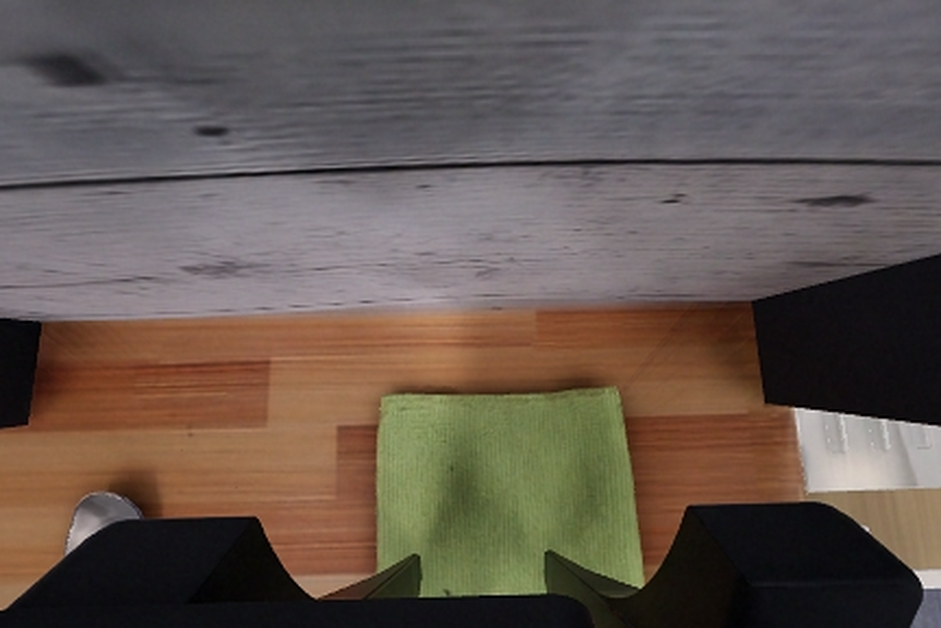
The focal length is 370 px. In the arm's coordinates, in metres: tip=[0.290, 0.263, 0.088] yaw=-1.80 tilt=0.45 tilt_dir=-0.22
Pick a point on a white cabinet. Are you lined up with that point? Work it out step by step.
White cabinet: pixel (933, 576)
Spot straight below the gripper: (482, 549)
Gap right in the picture ≈ 0.320 m
Gap up in the picture ≈ -0.082 m
Picture right, in the arm's axes = (cos(yaw), sin(yaw)) = (cos(-1.80), sin(-1.80)) = (-0.227, -0.974)
Picture up, in the arm's axes = (-sin(yaw), cos(yaw)) = (0.974, -0.227)
Move = gap right · picture right + gap up · picture up = 0.320 · (-0.227, -0.974) + (-0.082) · (0.974, -0.227) = (-0.153, -0.293) m
New position = tip + move = (0.290, 0.263) + (-0.153, -0.293) = (0.137, -0.030) m
Distance to move = √((-0.153)² + (-0.293)²) = 0.331 m
Lined up (within 0.02 m)? 0.331 ≥ 0.02, so no
